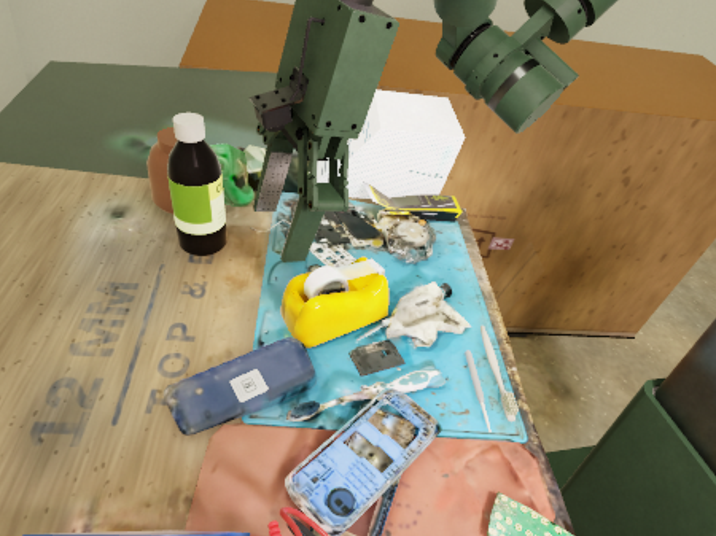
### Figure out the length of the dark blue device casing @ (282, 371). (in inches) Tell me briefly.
close to 4.9 in

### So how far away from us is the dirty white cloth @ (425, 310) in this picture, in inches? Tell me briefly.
Approximately 21.3 in.

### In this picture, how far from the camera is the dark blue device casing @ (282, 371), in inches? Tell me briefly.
Close to 18.2 in.

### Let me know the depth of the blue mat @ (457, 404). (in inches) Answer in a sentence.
It's 18.5 in away.

